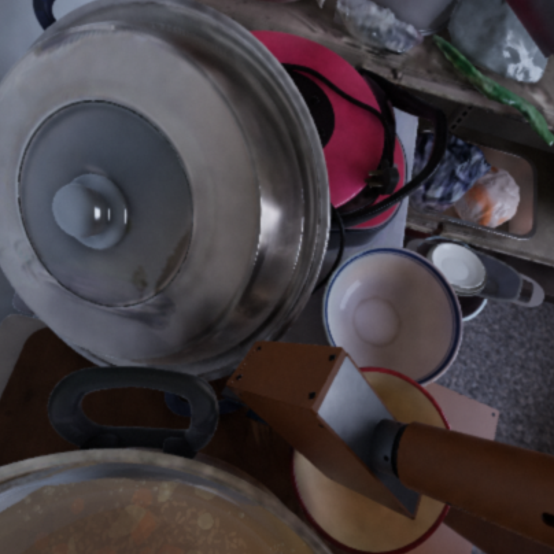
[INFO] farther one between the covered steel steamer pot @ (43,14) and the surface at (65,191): the covered steel steamer pot @ (43,14)
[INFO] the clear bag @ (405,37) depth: 628 mm
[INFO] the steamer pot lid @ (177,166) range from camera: 243 mm
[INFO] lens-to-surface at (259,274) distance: 257 mm
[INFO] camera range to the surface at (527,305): 990 mm
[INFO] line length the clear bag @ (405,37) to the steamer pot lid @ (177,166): 618 mm
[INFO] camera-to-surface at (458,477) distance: 152 mm
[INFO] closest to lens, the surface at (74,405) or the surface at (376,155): the surface at (74,405)
